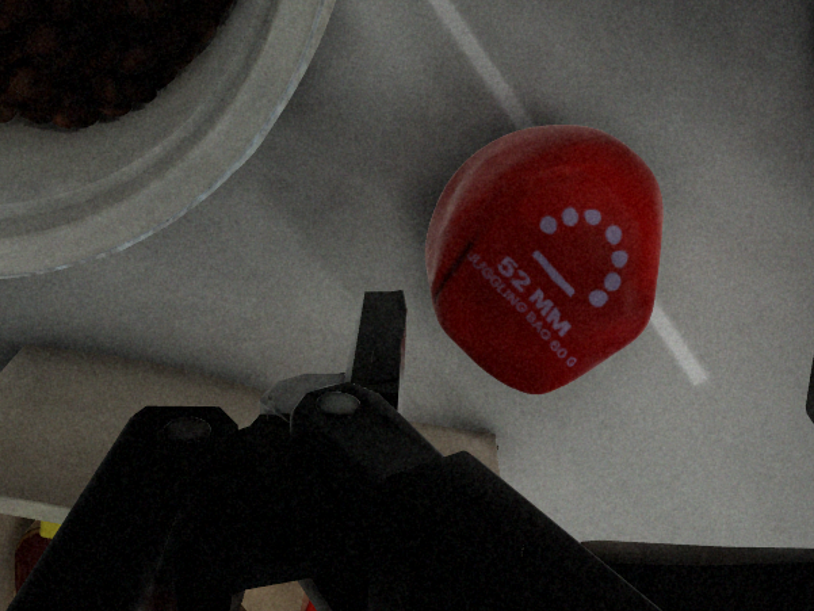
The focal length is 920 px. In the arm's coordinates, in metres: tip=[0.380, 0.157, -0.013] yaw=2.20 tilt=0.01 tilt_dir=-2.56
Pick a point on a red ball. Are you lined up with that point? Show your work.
Red ball: pixel (530, 316)
Where the gripper would land: (578, 286)
Error right in the picture ≈ -0.009 m
Error up in the picture ≈ -0.007 m
Picture right, in the arm's axes = (cos(yaw), sin(yaw)) = (cos(2.20), sin(2.20)) = (-0.589, 0.808)
Picture up, in the arm's axes = (-sin(yaw), cos(yaw)) = (-0.808, -0.589)
Move = error right × picture right + error up × picture up = -0.009 × (-0.589, 0.808) + (-0.007) × (-0.808, -0.589) = (0.011, -0.003) m
Target = tip + move = (0.380, 0.157) + (0.011, -0.003) = (0.391, 0.154) m
Distance to move = √(0.011² + (-0.003)²) = 0.011 m
Lined up (within 0.02 m)? 0.011 < 0.02, so yes
